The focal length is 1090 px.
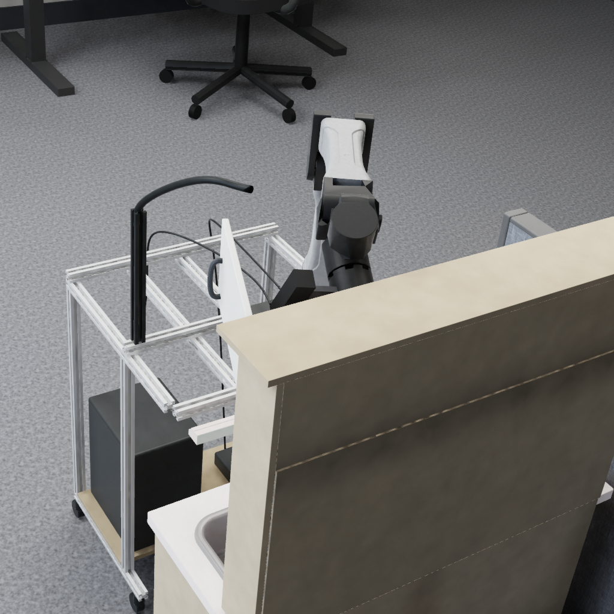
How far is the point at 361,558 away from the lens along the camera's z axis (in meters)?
1.396

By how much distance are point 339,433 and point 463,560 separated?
1.357 feet

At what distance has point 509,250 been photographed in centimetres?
140.5

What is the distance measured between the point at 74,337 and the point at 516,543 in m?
0.972

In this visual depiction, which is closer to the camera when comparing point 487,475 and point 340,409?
point 340,409

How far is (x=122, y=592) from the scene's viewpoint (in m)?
2.251

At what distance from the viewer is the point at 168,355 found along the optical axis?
294.3 centimetres

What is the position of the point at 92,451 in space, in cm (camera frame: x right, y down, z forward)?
(-44.6, 30.1, 227.6)

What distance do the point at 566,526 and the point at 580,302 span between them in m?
0.448

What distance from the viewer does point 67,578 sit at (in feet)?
7.447

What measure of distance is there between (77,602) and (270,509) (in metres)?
1.125

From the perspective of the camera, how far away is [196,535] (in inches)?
59.95

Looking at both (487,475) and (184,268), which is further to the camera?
(184,268)

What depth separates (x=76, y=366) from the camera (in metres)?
2.182

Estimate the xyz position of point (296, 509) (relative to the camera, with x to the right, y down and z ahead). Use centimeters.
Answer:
(-1.2, 23.4, 126.6)

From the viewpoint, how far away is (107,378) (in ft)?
9.309

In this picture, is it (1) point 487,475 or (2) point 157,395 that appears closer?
(1) point 487,475
